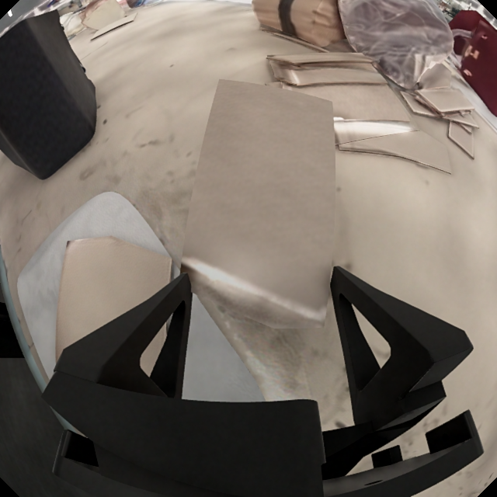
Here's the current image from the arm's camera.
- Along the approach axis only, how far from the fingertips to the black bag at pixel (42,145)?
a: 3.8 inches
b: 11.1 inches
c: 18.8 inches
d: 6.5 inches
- d
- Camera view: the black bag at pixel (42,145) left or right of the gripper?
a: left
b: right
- a
